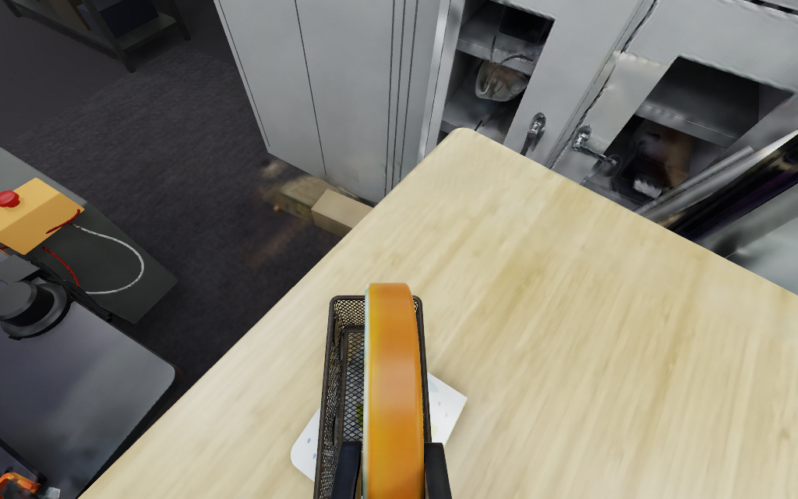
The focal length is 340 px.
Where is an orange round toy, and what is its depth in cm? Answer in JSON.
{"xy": [404, 447], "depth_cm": 11.1}
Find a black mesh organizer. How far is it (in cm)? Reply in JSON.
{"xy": [340, 341], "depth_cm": 24.4}
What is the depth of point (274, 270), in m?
1.349
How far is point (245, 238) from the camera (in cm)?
141.5
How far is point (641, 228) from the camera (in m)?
0.358
